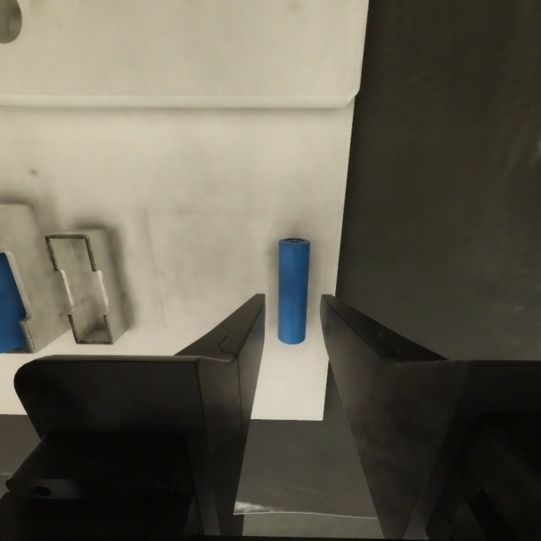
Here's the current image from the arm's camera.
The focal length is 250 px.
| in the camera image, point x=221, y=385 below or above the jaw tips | below |
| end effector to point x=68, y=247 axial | 12 millimetres |
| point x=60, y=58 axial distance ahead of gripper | 7 millimetres |
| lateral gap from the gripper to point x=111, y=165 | 79 millimetres to the left |
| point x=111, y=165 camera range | 108 millimetres |
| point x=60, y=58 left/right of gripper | left |
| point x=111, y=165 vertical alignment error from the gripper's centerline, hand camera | 58 millimetres up |
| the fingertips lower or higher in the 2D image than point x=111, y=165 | lower |
